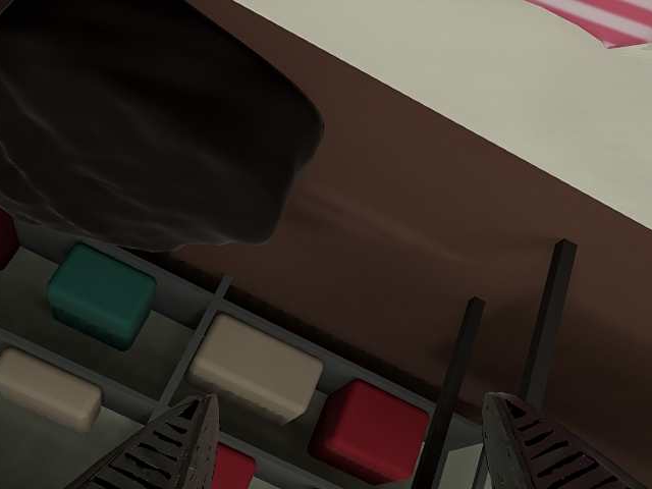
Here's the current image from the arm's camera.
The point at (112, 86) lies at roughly 134 cm from the camera.
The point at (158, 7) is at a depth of 144 cm.
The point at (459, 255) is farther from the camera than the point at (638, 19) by 161 cm.
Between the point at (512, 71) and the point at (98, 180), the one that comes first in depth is the point at (512, 71).
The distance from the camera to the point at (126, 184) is 154 cm.
